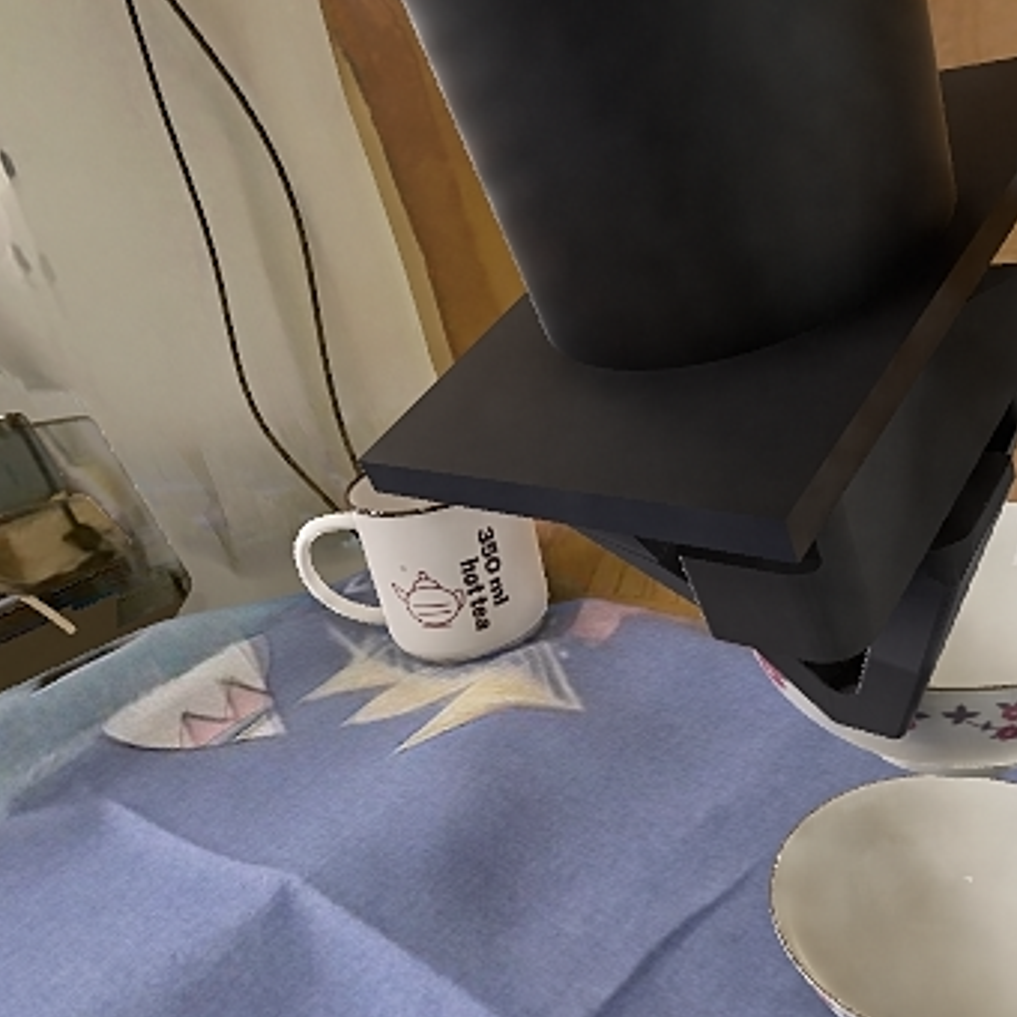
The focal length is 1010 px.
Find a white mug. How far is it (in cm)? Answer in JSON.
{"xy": [489, 587], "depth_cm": 46.2}
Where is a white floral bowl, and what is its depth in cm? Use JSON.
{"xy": [1003, 988], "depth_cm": 25.6}
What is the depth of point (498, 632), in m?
0.471
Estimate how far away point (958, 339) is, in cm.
13.1
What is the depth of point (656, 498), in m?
0.107
